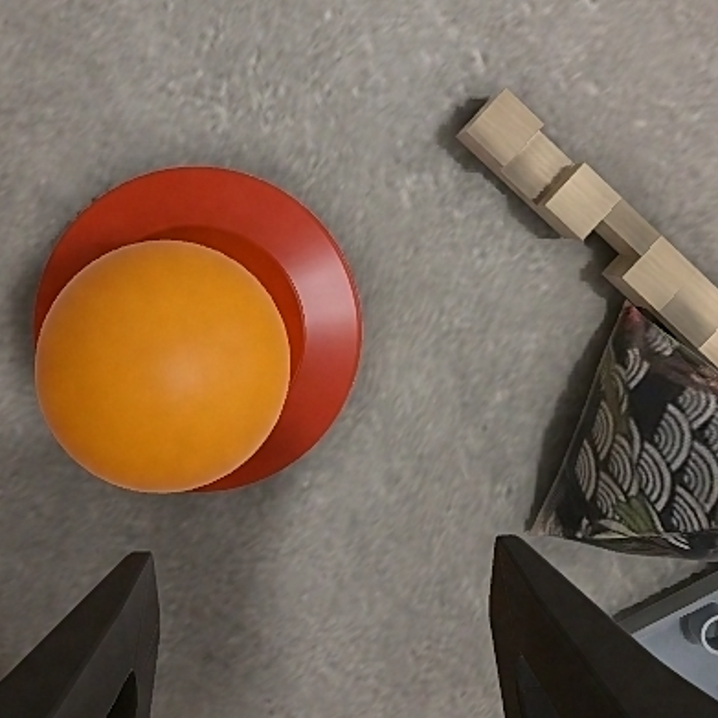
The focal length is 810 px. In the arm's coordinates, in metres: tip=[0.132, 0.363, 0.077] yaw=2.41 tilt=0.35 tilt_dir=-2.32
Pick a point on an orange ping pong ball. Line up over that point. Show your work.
Orange ping pong ball: pixel (166, 331)
Where the gripper would land: (317, 438)
Error right in the picture ≈ -0.022 m
Error up in the picture ≈ 0.034 m
Picture right, in the arm's axes = (cos(yaw), sin(yaw)) = (cos(2.41), sin(2.41)) = (-0.744, 0.668)
Picture up, in the arm's axes = (-sin(yaw), cos(yaw)) = (-0.668, -0.744)
Move = error right × picture right + error up × picture up = -0.022 × (-0.744, 0.668) + 0.034 × (-0.668, -0.744) = (-0.006, -0.040) m
Goal = tip + move = (0.132, 0.363) + (-0.006, -0.040) = (0.126, 0.323) m
Length of the move = √((-0.006)² + (-0.040)²) = 0.040 m
Lined up already (within 0.02 m)? 0.040 ≥ 0.02, so no
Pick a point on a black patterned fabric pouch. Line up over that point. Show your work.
Black patterned fabric pouch: pixel (649, 419)
Where the gripper would land: (317, 438)
Error right in the picture ≈ 0.064 m
Error up in the picture ≈ 0.009 m
Picture right, in the arm's axes = (cos(yaw), sin(yaw)) = (cos(2.41), sin(2.41)) = (-0.744, 0.668)
Picture up, in the arm's axes = (-sin(yaw), cos(yaw)) = (-0.668, -0.744)
Move = error right × picture right + error up × picture up = 0.064 × (-0.744, 0.668) + 0.009 × (-0.668, -0.744) = (-0.054, 0.036) m
Goal = tip + move = (0.132, 0.363) + (-0.054, 0.036) = (0.078, 0.399) m
Length of the move = √((-0.054)² + 0.036²) = 0.065 m
Lined up already (within 0.02 m)? 0.065 ≥ 0.02, so no
